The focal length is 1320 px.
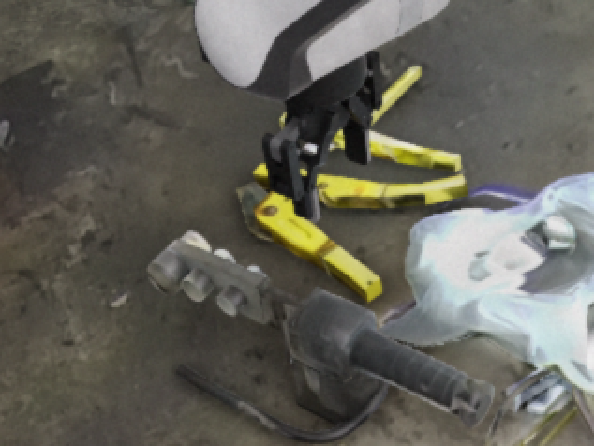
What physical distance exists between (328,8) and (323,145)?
308mm

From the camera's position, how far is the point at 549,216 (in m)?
1.26

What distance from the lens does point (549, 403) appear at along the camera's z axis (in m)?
1.15

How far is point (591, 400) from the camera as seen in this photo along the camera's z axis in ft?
3.65

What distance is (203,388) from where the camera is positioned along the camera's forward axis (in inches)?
47.87

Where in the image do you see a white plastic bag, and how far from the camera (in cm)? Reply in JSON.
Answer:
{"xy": [499, 268], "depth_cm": 123.9}

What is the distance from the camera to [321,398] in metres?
1.16

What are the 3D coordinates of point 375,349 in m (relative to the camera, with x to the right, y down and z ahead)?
(0.066, 0.105, 1.096)

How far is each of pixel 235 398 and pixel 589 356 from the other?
32.5 cm

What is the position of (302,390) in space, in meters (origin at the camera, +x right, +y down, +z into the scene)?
(0.005, 0.149, 1.172)

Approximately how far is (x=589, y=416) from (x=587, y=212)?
197 millimetres

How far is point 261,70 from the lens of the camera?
0.83 meters

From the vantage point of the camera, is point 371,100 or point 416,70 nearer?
point 371,100

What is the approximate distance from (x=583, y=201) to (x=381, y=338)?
0.786ft

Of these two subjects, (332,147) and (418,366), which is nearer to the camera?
(418,366)

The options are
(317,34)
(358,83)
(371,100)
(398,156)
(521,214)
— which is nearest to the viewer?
(317,34)

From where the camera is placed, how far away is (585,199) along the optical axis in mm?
1187

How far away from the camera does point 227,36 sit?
827 millimetres

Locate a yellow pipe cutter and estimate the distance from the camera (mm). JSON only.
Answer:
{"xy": [283, 227], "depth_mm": 1324}

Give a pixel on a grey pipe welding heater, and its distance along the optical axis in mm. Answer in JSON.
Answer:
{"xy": [328, 388], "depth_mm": 1143}
